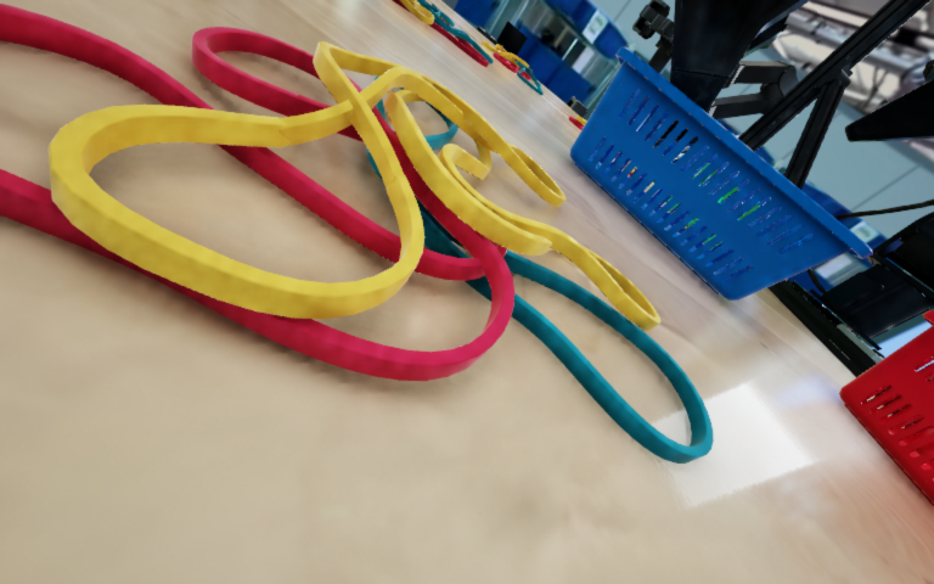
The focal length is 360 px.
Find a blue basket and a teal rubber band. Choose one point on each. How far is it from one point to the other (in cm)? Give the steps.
Blue basket: pixel (747, 251), depth: about 18.6 cm
Teal rubber band: pixel (664, 363), depth: about 8.3 cm
Gap across the image: about 10.7 cm
Depth gap = 18.6 - 8.3 = 10.3 cm
Distance = sqrt(gap across the image^2 + depth gap^2) = sqrt(10.7^2 + 10.3^2) = 14.9 cm
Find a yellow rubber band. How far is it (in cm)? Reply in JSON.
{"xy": [493, 215], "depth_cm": 5.4}
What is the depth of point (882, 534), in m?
0.099
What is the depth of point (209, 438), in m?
0.028
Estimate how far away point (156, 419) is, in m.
0.027
